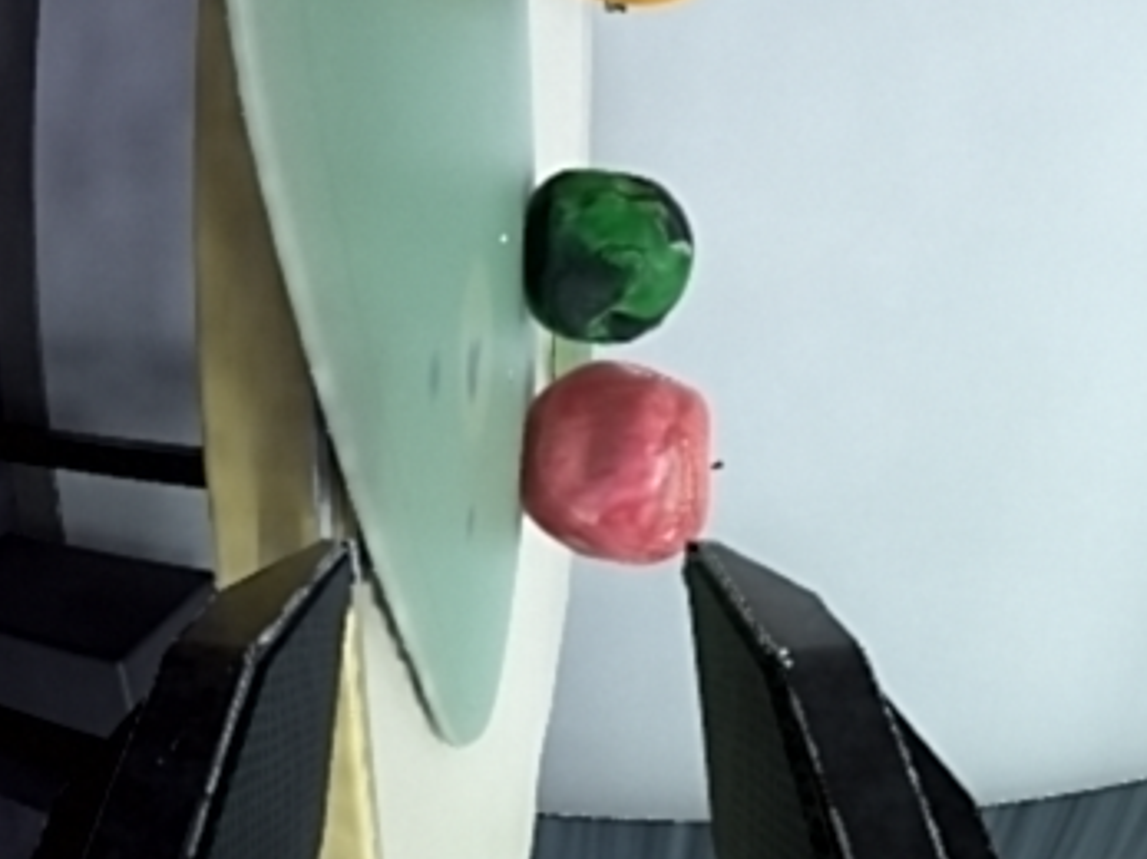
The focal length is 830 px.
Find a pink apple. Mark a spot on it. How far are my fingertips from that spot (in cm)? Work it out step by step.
Where the fingertips would meet: at (518, 559), depth ~ 8.9 cm
Pink apple: at (636, 434), depth ~ 26.3 cm
Ahead = object depth - fingertip depth = 26.3 - 8.9 = 17.4 cm
Right of the fingertips ~ 3.5 cm
Down from the fingertips ~ 1.1 cm
Total distance = sqrt(ahead**2 + right**2 + down**2) = sqrt(17.4**2 + 3.5**2 + 1.1**2) = 17.8 cm
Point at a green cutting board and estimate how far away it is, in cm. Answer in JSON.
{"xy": [418, 44], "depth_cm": 11.5}
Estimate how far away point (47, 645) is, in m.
0.74
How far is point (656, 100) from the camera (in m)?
0.85
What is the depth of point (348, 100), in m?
0.09
